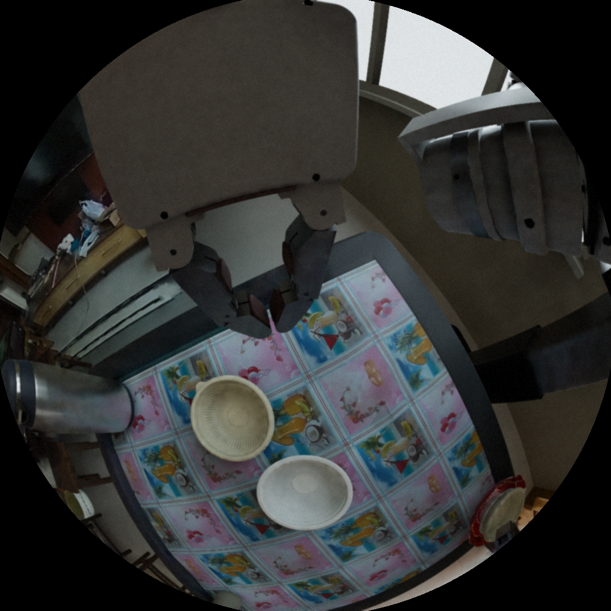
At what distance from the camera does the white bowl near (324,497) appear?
27.5 centimeters.
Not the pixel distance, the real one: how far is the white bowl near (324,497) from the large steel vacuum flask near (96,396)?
45.6 centimeters.
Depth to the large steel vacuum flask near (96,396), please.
23.5 centimeters.
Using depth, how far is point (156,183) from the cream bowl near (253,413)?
36.9 centimeters.
